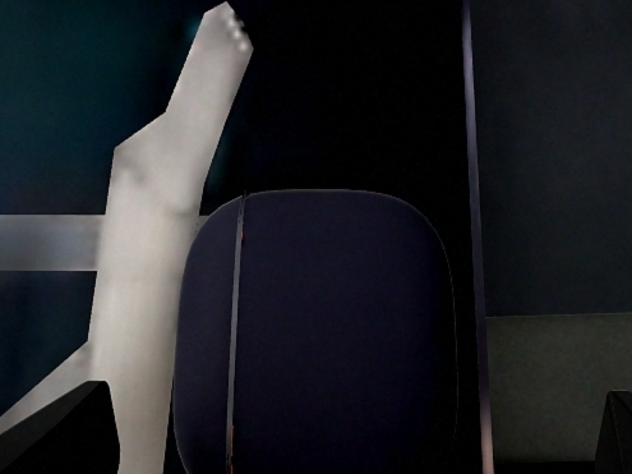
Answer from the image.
Does the surface at [30, 426] appear closer to the camera than the earbud case at pixel [322, 307] in this picture? Yes or no?
Answer: Yes
Report the depth value at the surface at [526, 77]. No need to be exact.
Answer: The depth is 41 in.
What is the direct line distance between the earbud case at pixel [322, 307] and the surface at [268, 193]? No need to be exact.
Answer: roughly 1 in
